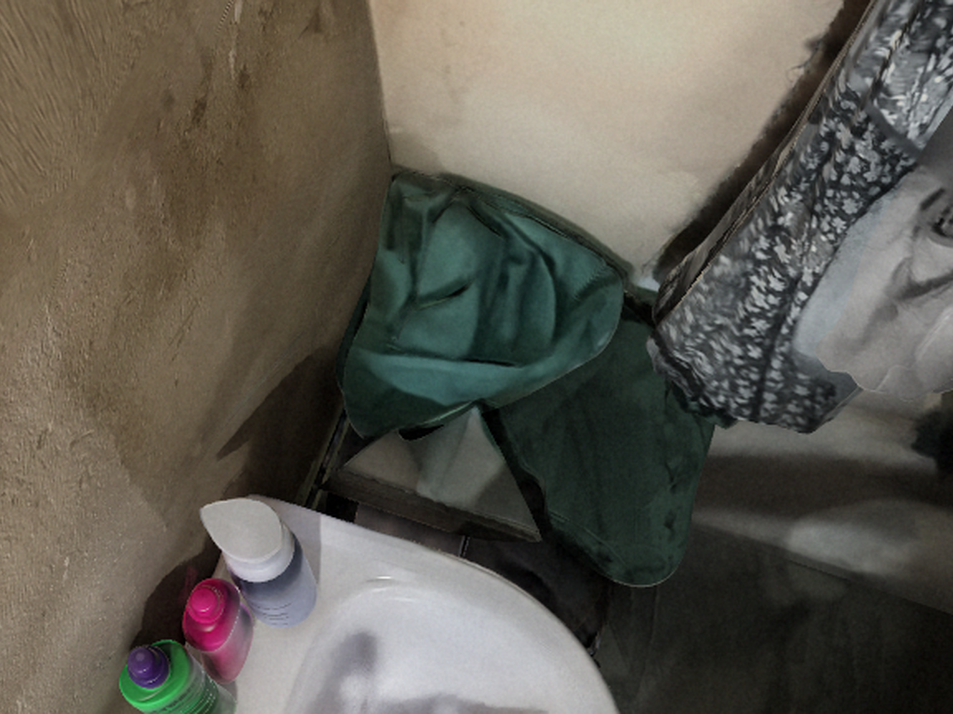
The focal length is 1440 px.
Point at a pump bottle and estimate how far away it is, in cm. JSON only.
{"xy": [272, 561], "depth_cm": 103.8}
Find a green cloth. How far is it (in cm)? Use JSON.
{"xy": [472, 291], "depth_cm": 128.8}
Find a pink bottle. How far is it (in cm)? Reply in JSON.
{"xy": [220, 645], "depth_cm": 105.0}
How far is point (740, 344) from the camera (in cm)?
107.7
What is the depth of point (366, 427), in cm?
132.2
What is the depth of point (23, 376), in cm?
73.3
